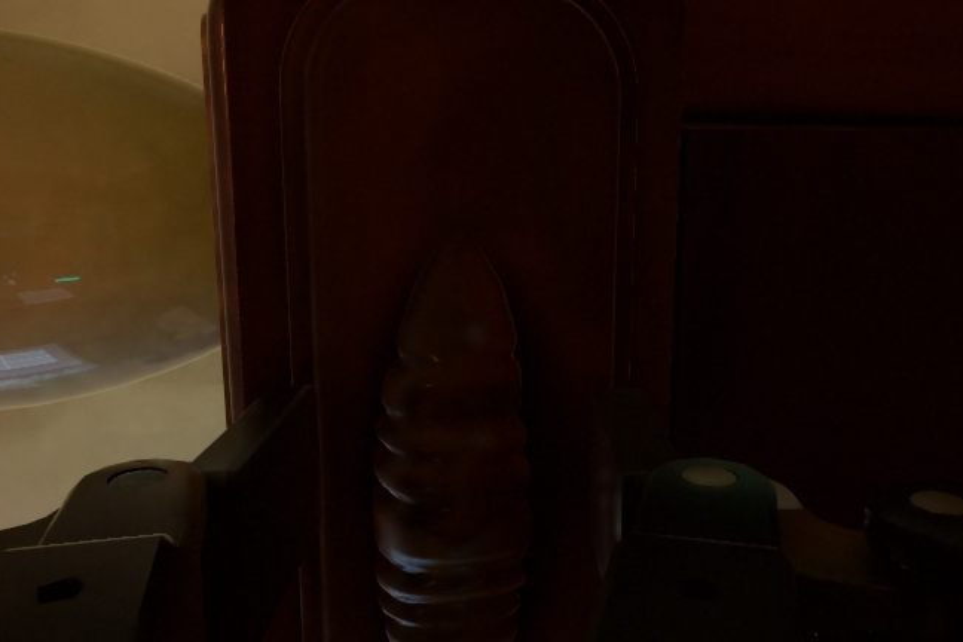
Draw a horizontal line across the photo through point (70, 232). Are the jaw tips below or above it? Below
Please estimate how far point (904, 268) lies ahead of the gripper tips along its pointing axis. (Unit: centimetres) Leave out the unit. 18.4
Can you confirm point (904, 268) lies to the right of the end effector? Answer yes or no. Yes
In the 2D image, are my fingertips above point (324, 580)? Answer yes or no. Yes
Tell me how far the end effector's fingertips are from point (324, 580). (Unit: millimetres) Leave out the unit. 35
